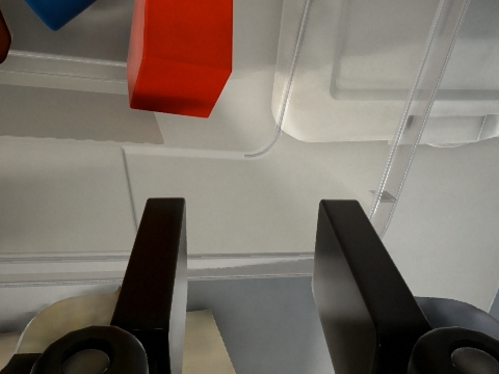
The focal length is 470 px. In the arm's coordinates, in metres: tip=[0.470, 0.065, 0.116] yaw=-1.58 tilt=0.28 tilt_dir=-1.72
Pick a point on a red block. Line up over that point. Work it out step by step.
Red block: at (181, 33)
Where the gripper would land: (163, 103)
Error right in the picture ≈ 0.007 m
Error up in the picture ≈ 0.026 m
Picture right, in the arm's axes = (cos(yaw), sin(yaw)) = (cos(-1.58), sin(-1.58)) = (-0.009, -1.000)
Picture up, in the arm's axes = (-sin(yaw), cos(yaw)) = (1.000, -0.009)
Move = error right × picture right + error up × picture up = 0.007 × (-0.009, -1.000) + 0.026 × (1.000, -0.009) = (0.026, -0.007) m
New position = tip + move = (0.470, 0.065) + (0.026, -0.007) = (0.496, 0.058) m
Distance to move = √(0.026² + (-0.007)²) = 0.027 m
Lined up before the move (within 0.02 m)? 0.027 ≥ 0.02, so no
